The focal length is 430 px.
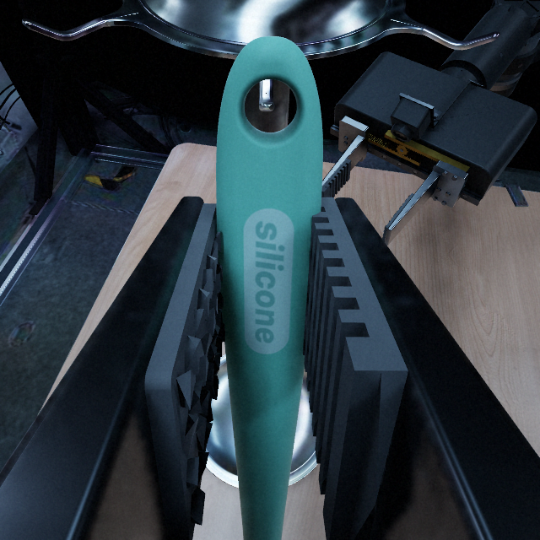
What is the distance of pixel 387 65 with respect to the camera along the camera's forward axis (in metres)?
0.379

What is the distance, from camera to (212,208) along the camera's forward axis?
0.204 ft

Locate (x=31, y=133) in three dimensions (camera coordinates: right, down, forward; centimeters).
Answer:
(-91.1, -52.1, 164.1)

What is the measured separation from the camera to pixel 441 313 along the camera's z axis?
1.690 ft

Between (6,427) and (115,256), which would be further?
(115,256)

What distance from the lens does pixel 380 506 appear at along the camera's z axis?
1.50 inches

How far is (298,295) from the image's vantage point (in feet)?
0.209

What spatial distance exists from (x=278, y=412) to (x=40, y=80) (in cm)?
163.7

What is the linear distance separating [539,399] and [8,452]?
1.051 meters

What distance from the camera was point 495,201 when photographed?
2.075 ft

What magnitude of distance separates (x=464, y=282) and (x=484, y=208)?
0.146 m

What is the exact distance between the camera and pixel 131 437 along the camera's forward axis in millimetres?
29

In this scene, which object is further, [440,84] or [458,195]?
[440,84]

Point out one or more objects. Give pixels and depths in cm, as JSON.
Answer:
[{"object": "teal handled basting brush", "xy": [262, 230], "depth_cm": 5.9}]

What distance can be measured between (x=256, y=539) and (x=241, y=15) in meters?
0.125

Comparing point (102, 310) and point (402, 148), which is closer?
point (402, 148)

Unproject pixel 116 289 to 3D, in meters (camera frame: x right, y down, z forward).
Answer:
(-0.188, 0.024, 0.523)

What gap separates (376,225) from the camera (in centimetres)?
59.7
